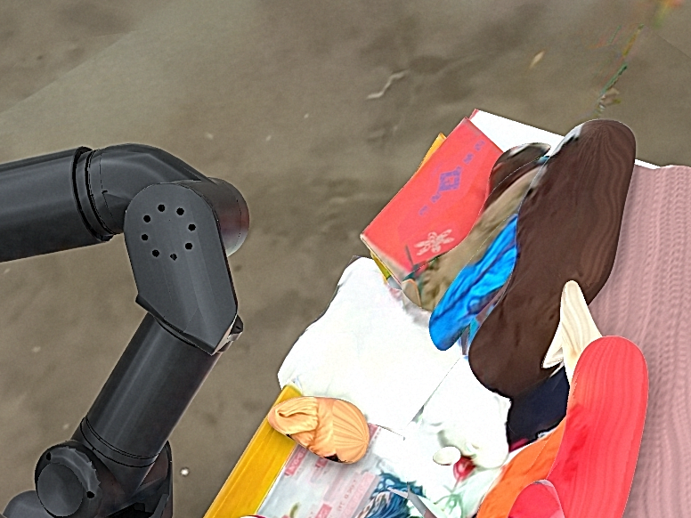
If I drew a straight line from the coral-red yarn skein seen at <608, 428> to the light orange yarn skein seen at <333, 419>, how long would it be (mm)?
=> 404
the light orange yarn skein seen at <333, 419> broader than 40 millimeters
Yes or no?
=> yes
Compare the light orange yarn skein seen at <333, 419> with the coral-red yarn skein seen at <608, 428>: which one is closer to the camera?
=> coral-red yarn skein
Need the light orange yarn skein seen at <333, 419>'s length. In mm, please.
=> 139
